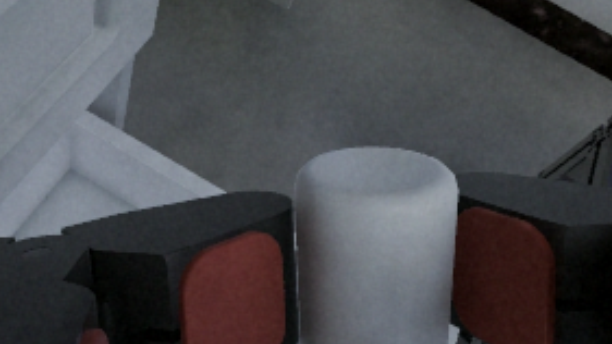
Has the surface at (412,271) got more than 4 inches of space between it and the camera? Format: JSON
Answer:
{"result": true}
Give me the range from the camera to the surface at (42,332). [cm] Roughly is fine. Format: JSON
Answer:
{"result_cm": 10}
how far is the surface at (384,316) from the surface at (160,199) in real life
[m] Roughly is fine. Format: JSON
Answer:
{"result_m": 0.40}
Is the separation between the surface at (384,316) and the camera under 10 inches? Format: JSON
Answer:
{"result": true}
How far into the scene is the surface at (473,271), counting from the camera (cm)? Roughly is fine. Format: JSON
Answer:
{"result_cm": 17}
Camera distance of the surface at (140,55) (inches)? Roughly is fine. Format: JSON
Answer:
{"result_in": 41}
